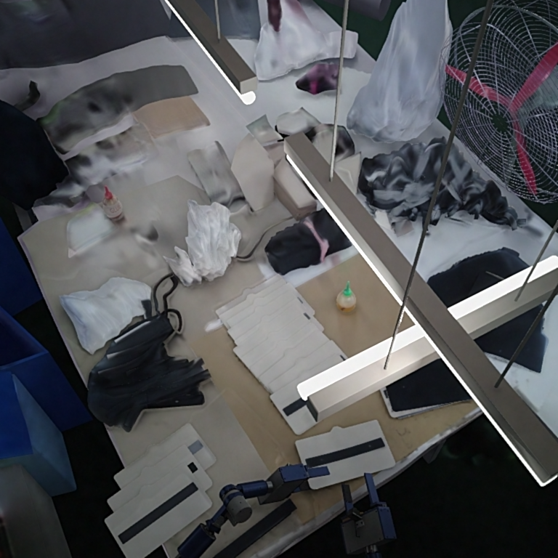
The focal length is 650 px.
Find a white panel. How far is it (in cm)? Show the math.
Location: (282, 381)
Opposite edges: (278, 377), (340, 349)
Size in the image = sqrt((340 - 278)**2 + (377 - 349)**2) = 68 px
True size ~ 23.8 cm
Depth = focal length * true size / size in the image = 650 * 23.8 / 68 = 227.5 cm
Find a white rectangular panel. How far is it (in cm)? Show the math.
Location: (370, 457)
Opposite edges: (337, 426), (352, 478)
Size in the image = sqrt((352 - 337)**2 + (478 - 426)**2) = 54 px
True size ~ 16.9 cm
Depth = focal length * true size / size in the image = 650 * 16.9 / 54 = 203.4 cm
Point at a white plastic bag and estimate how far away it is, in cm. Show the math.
Location: (102, 325)
Opposite edges: (74, 325), (150, 287)
Size in the image = sqrt((150 - 74)**2 + (325 - 287)**2) = 85 px
True size ~ 29.6 cm
Depth = focal length * true size / size in the image = 650 * 29.6 / 85 = 226.4 cm
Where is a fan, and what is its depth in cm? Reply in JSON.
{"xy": [537, 92], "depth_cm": 240.8}
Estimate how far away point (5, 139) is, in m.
2.747
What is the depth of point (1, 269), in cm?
299.4
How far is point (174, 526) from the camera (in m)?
1.907
